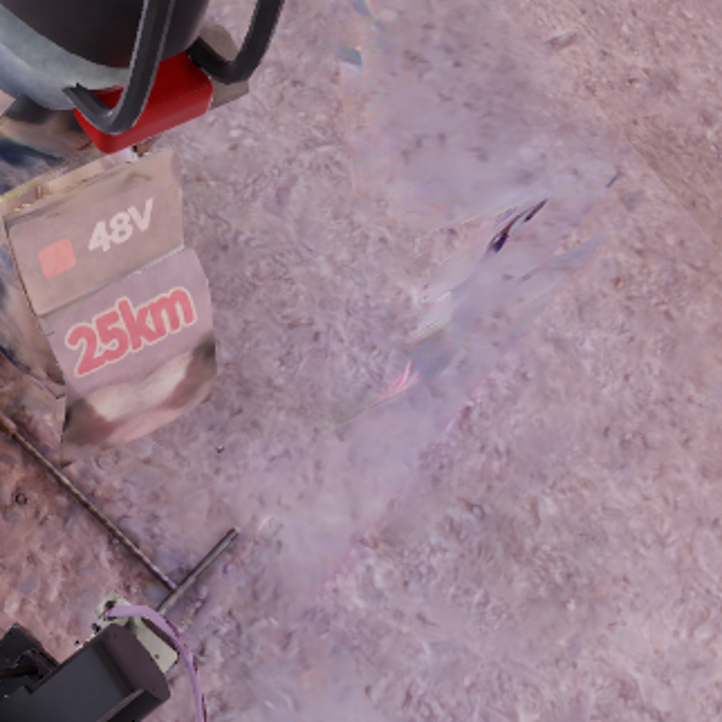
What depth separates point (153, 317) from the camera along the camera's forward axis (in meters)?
1.127

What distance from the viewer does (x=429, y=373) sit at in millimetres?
1506

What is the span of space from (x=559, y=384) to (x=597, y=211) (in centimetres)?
26.7

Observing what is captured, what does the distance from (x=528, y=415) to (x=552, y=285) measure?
0.608 ft

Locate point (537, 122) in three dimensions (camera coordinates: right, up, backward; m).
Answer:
(0.232, 0.315, -1.733)

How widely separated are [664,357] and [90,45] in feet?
3.197

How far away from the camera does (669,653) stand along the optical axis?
1429 millimetres

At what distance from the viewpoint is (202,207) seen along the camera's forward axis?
154.1cm

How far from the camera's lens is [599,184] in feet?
5.600

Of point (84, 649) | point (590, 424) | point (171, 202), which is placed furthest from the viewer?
point (590, 424)

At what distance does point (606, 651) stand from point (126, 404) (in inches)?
23.08

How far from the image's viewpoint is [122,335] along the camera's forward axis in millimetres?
1115

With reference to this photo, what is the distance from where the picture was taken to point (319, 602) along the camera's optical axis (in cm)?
136.3

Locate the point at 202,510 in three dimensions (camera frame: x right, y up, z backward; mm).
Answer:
(-164, -154, -1375)

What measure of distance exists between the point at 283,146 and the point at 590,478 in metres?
0.540

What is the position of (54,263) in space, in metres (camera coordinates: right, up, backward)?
(-0.247, 0.079, -1.062)

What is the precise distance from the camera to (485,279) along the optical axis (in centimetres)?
159.1

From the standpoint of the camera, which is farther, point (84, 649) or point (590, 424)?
point (590, 424)

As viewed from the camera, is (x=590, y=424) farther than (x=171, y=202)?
Yes

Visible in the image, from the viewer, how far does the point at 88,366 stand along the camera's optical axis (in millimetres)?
1111

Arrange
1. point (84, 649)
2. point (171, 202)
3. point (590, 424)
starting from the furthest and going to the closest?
point (590, 424) → point (171, 202) → point (84, 649)

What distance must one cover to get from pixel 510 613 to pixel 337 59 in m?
0.737
